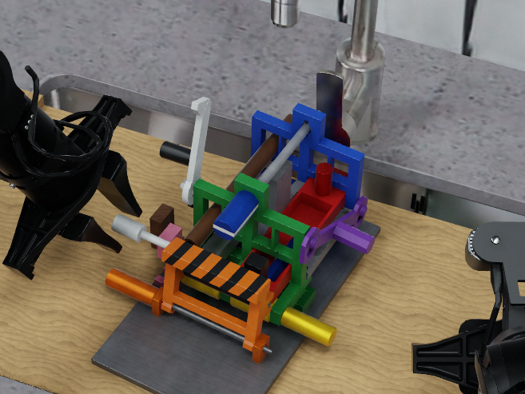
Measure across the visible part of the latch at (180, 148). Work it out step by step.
Actual size ≈ 3.8 cm
Edge pixels: (160, 146), (203, 151)
Size in the image = √((203 - 160)² + (151 - 146)²) = 43 px
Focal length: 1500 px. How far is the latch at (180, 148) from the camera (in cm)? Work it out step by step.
Distance = focal length · actual size / size in the image = 1500 · 3.8 / 43 = 132.6 cm
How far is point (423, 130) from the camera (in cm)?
148.0
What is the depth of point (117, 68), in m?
1.528
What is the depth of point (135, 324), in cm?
130.2
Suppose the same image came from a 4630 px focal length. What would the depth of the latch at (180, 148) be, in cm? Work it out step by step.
Distance = focal length · actual size / size in the image = 4630 · 3.8 / 43 = 409.2 cm
